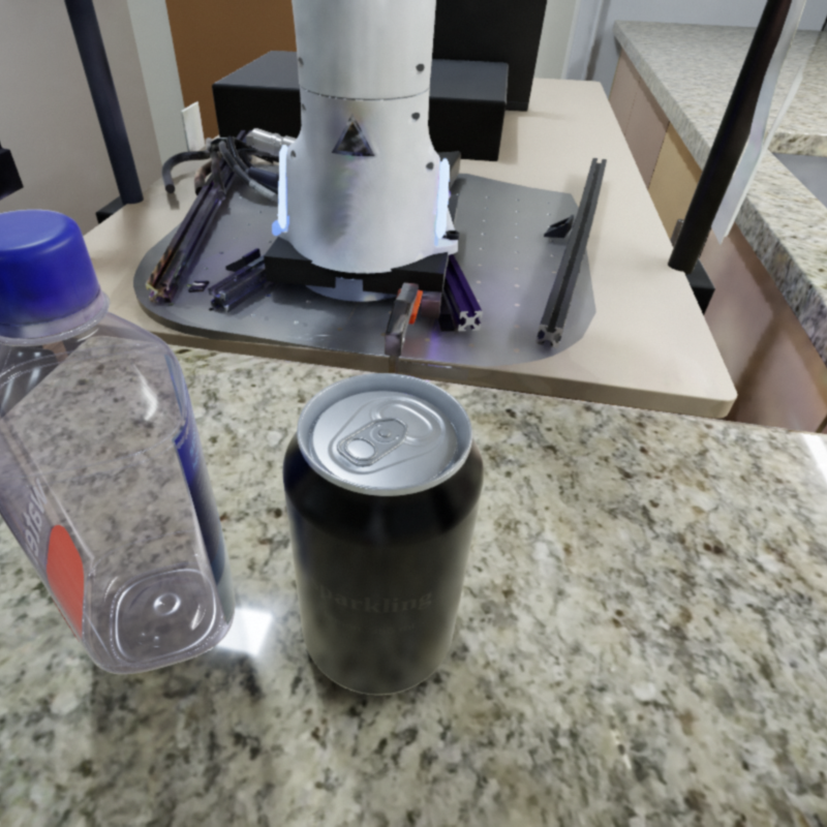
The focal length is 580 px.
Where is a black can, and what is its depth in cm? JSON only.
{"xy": [373, 477], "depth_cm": 16.9}
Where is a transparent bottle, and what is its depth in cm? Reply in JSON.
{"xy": [72, 461], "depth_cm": 16.1}
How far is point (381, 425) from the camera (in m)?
0.19
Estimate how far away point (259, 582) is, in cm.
27.8
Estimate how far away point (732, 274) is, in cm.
75.3
